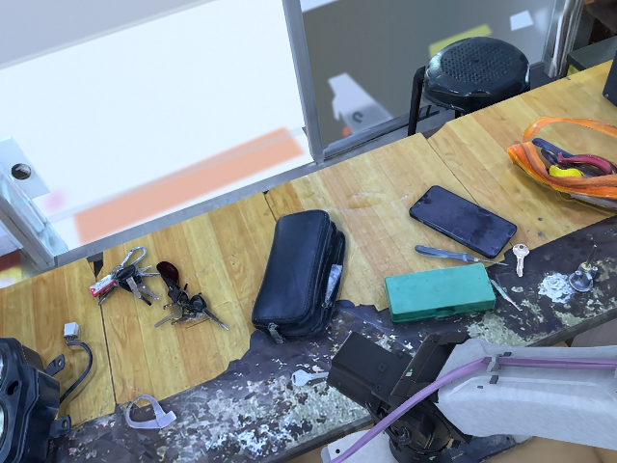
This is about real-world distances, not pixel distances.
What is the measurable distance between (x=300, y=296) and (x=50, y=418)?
0.38 m

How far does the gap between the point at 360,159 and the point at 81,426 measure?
25.28 inches

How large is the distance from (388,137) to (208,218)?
150.2cm

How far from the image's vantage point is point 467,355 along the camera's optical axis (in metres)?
0.44

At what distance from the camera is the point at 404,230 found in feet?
3.12

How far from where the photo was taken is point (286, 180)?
2.31 metres

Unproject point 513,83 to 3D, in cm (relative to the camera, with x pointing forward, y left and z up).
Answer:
(183.2, -65.9, 47.6)

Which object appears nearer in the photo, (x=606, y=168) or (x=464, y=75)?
(x=606, y=168)

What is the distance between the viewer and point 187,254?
0.98m

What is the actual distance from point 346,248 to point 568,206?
1.212ft

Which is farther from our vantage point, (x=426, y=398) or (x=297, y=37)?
(x=297, y=37)

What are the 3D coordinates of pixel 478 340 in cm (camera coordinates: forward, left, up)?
(44.6, -13.3, -8.6)

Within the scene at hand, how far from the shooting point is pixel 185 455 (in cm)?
76.7

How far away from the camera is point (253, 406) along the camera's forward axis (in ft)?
2.62

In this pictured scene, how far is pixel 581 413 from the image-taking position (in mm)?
337

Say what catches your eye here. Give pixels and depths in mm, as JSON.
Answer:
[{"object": "silver lock cylinder", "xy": [581, 285], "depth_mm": 836}, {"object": "black zip pouch", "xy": [305, 245], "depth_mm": 889}, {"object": "black smartphone", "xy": [484, 228], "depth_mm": 918}, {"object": "orange tool bag", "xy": [592, 189], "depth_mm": 865}, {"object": "green box", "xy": [449, 285], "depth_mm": 834}]

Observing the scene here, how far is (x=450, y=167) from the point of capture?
1.02m
